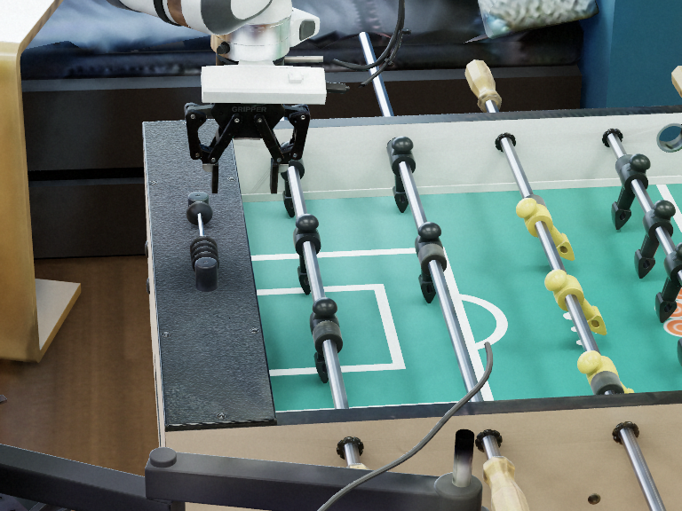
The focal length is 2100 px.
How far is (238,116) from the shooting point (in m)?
2.348

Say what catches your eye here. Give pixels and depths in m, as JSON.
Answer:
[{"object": "foosball rod", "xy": [313, 285], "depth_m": 2.514}, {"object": "black score counter", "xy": [210, 271], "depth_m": 2.417}]

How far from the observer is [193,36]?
13.276 feet

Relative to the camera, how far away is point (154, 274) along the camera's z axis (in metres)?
2.464

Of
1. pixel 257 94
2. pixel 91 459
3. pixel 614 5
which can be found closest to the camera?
pixel 257 94

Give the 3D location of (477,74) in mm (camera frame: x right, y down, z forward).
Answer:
(196, -262, 3030)

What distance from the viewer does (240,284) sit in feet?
8.021

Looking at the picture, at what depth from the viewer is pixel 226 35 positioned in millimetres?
2285

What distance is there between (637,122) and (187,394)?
919 millimetres

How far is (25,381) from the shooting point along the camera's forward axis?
12.586ft

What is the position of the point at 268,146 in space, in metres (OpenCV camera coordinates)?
(-0.082, -0.123, 2.370)

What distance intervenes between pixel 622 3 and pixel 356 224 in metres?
1.242

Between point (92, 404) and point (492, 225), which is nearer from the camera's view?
point (492, 225)

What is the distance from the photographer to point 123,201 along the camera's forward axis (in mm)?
4164

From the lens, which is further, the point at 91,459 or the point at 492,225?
the point at 91,459

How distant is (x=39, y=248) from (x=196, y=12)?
6.837 feet

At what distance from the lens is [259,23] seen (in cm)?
226.9

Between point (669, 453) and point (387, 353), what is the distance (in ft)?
1.331
